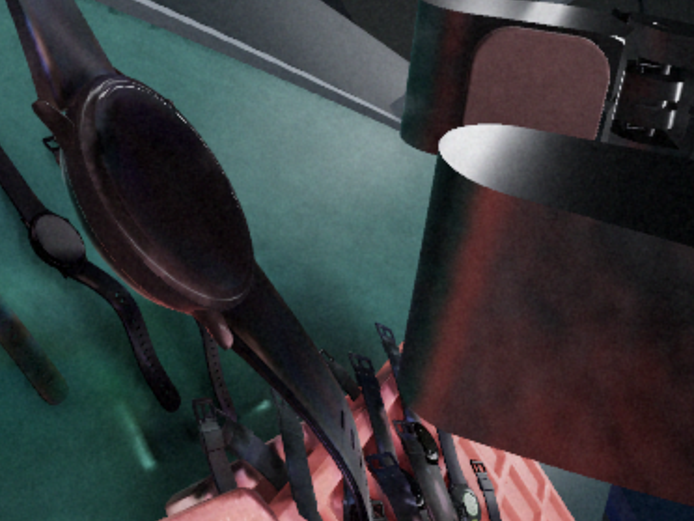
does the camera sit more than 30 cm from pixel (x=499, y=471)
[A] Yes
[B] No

A

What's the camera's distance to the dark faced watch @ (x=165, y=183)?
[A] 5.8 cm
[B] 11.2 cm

B

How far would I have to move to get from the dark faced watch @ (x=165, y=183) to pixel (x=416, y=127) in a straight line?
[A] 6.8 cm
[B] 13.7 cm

A

